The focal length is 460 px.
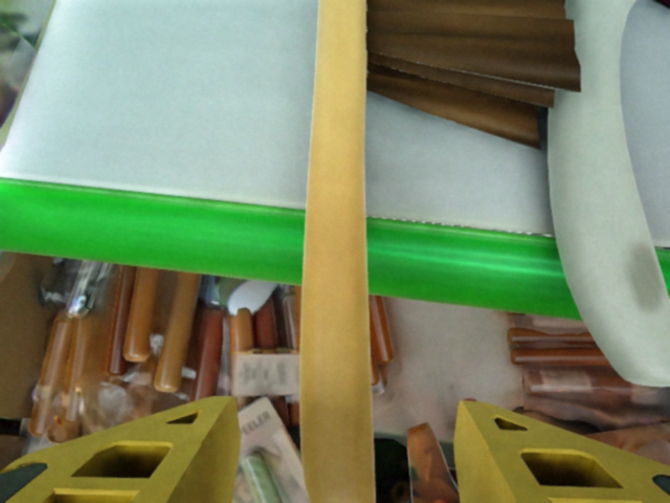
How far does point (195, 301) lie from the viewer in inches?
18.16

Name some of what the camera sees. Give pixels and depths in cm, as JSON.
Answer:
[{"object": "yellow wooden brush", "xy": [430, 42], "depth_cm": 14.5}, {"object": "white spoon", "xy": [248, 291], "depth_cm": 45.8}]

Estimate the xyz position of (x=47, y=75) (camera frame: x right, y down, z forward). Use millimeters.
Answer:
(-115, -70, 185)

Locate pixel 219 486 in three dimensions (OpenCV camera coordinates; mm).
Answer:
(-20, 41, 82)

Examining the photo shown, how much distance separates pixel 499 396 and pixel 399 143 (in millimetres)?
379

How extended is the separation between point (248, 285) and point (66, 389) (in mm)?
207

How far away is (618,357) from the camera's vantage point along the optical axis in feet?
0.42

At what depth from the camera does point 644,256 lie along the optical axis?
0.13 meters

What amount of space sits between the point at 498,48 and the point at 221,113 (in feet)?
0.33

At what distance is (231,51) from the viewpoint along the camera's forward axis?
18.7cm

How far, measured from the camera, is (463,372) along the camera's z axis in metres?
0.48

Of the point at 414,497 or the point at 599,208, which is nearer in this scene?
the point at 599,208

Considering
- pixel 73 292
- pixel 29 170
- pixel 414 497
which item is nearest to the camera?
pixel 29 170

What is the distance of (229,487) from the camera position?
0.09 m

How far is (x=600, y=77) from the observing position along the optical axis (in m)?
0.15

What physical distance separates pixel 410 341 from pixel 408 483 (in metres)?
0.14

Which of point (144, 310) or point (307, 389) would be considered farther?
point (144, 310)

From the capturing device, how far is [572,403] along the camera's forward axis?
449mm
